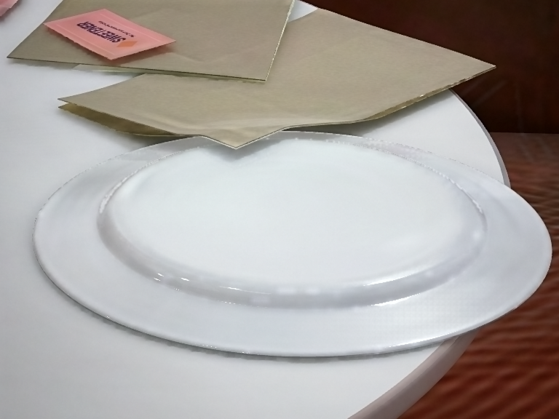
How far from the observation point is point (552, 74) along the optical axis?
1.574 meters

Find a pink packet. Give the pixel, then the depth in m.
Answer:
(104,24), 0.981 m

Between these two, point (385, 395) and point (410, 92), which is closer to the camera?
point (385, 395)

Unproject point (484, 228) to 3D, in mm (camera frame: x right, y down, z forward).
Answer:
(75, 7, 788)

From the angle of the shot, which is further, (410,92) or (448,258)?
(410,92)

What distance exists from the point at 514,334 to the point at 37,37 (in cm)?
42.6

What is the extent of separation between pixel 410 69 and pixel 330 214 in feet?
0.566

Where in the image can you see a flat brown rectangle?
[324,62]

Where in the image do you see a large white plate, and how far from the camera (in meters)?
(357,268), 0.747 meters

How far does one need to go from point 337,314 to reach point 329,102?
0.193 m

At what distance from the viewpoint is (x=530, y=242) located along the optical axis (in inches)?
31.06

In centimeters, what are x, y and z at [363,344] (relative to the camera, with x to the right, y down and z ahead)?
(2.8, 4.5, 71.6)

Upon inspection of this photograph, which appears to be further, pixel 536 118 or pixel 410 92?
pixel 536 118

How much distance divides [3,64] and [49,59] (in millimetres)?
21

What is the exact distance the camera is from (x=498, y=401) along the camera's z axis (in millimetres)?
1220

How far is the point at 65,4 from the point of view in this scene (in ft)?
3.330

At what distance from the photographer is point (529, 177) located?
4.925 ft

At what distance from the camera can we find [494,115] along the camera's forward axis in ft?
5.217

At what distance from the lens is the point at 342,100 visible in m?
0.906

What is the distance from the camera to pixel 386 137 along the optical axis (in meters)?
0.884
